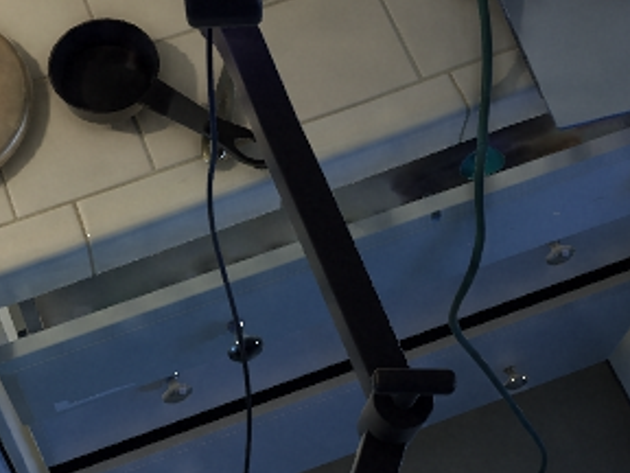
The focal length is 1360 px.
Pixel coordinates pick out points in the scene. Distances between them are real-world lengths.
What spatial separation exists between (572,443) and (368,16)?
38.85 inches

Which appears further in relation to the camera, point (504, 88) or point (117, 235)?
point (504, 88)

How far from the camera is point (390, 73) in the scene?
3.526ft

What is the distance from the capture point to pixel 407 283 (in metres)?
1.189

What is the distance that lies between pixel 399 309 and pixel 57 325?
468 millimetres

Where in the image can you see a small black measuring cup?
[108, 66]

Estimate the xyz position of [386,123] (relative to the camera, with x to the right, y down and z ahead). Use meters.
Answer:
(0.053, -0.085, 1.051)

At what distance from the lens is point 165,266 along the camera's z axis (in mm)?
1104

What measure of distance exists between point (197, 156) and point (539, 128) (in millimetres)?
313

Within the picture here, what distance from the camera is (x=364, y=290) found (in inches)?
25.57

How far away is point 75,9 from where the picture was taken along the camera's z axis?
1.089 metres

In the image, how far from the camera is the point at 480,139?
3.445 ft

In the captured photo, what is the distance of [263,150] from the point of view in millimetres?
700

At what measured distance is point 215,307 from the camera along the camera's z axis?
1.065 meters

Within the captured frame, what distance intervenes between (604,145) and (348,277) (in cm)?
52.3

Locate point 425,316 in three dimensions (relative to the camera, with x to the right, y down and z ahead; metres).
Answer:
(0.118, 0.087, 1.492)
